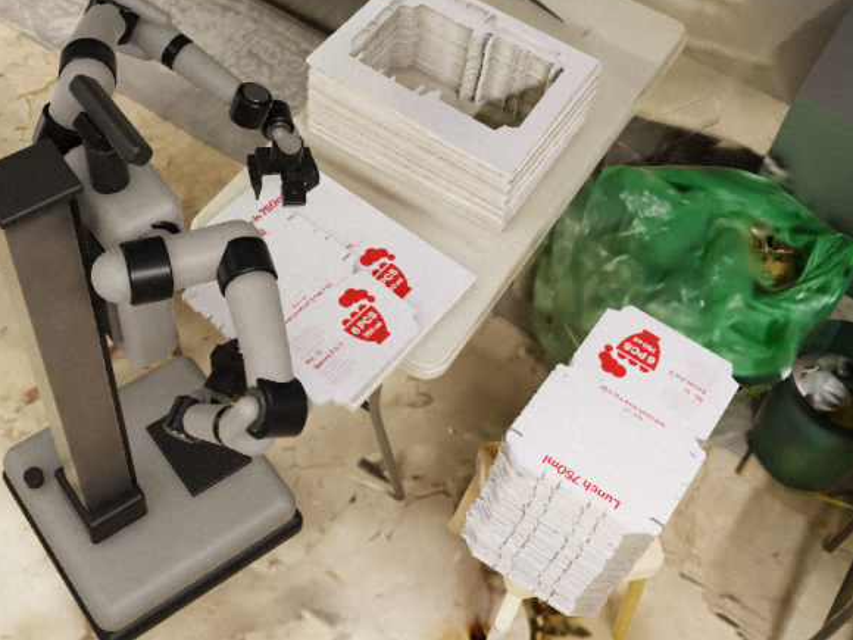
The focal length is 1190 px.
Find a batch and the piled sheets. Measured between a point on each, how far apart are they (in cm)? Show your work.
Batch: at (636, 433), depth: about 198.4 cm
Piled sheets: at (521, 553), depth: about 214.1 cm
Offset across the image: about 30.0 cm
Depth offset = 214.1 - 198.4 = 15.7 cm
Straight-line distance = sqrt(offset across the image^2 + depth offset^2) = sqrt(30.0^2 + 15.7^2) = 33.9 cm
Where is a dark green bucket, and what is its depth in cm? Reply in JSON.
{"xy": [800, 414], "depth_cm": 263.5}
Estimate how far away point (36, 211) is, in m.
1.646
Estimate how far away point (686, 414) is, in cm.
201.4
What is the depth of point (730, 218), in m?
2.812
